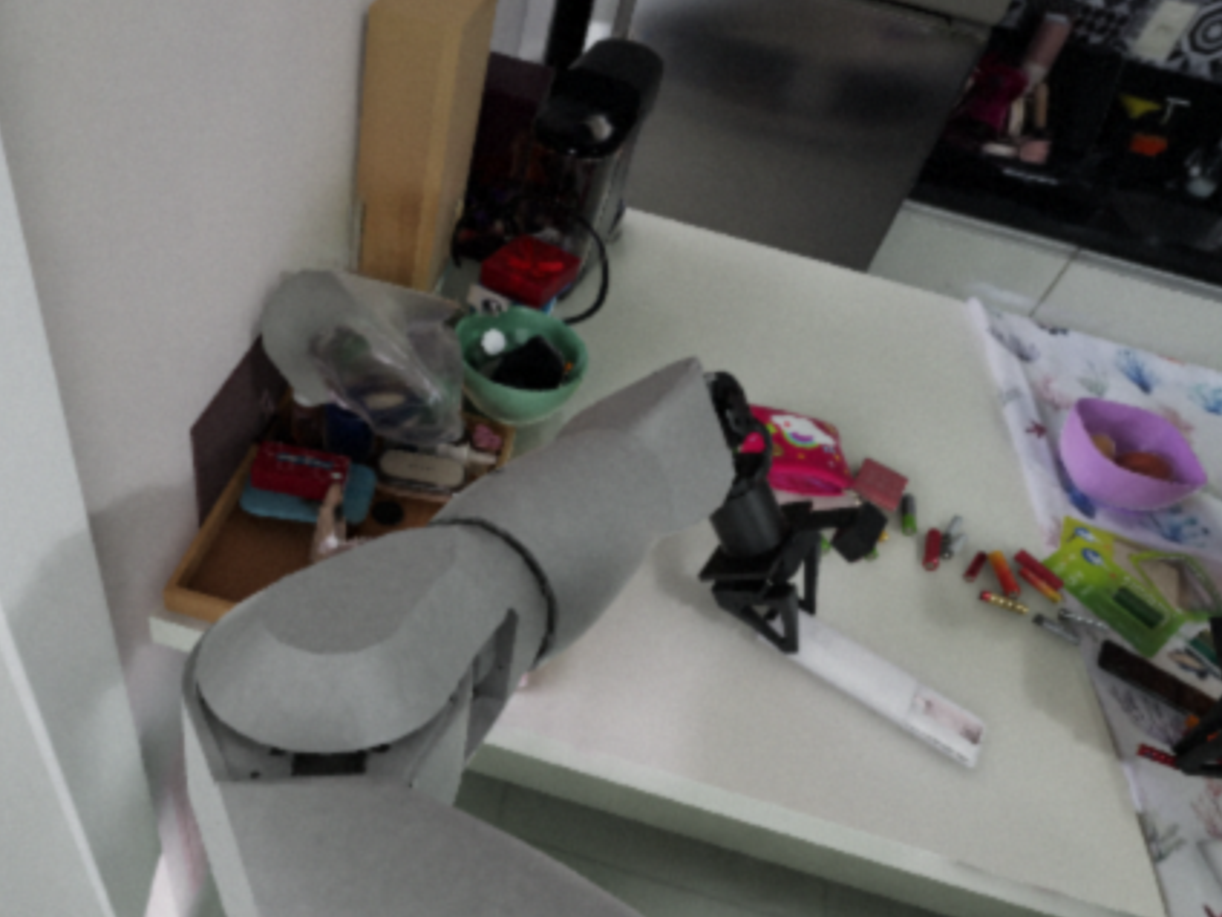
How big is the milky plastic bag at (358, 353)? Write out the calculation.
True size ≈ 17.9 cm
Opposite edges: (262, 329), (463, 379)
Apparent size = √((463 − 262)² + (379 − 329)²) = 207 px
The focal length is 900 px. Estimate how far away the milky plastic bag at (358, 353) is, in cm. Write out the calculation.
Distance from the camera = focal length × true size ÷ apparent size = 900 × 17.9 ÷ 207 = 77.8 cm
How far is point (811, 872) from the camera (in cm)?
173.3
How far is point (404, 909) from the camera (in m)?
0.261
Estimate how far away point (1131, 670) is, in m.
0.825
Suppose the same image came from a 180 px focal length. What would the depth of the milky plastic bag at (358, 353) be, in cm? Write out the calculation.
Distance from the camera = focal length × true size ÷ apparent size = 180 × 17.9 ÷ 207 = 15.6 cm
